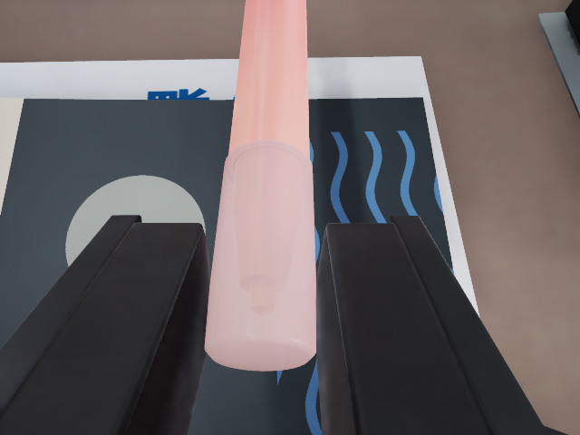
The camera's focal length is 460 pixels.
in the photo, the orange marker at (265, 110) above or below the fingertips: Above
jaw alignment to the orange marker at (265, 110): Left 0 millimetres, up 24 millimetres
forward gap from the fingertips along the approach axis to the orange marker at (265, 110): 13 millimetres
